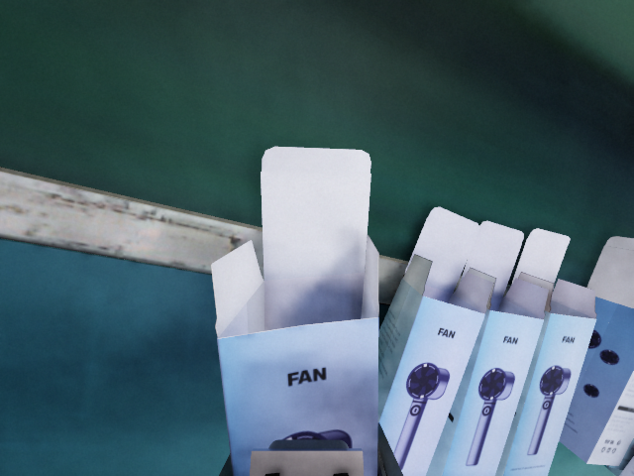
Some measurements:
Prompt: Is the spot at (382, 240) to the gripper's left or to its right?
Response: Right, I think.

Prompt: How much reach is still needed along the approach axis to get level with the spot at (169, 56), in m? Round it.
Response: About 0.03 m, forward only.

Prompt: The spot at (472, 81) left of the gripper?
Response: No

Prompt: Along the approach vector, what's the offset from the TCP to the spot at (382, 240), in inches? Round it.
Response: It's 4 in.

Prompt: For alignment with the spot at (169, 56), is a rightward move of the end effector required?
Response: No

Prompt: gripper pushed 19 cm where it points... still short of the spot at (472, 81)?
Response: No

